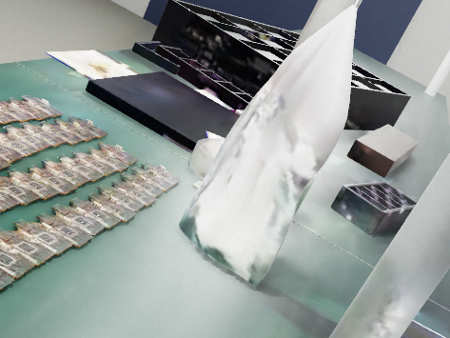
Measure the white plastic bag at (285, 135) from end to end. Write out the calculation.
Actual span ≈ 33.6 cm
Edge pixels: (215, 260), (356, 10)
Span in pixels = sqrt((356 - 215)^2 + (260 - 10)^2) = 287 px
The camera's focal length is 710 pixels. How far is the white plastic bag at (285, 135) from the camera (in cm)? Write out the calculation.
Depth = focal length * actual span / span in pixels = 710 * 33.6 / 287 = 83.1 cm
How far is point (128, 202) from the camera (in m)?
0.947
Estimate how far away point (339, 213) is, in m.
1.335
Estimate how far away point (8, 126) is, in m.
0.980
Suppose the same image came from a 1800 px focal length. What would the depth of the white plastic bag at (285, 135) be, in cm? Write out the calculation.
Depth = focal length * actual span / span in pixels = 1800 * 33.6 / 287 = 210.7 cm
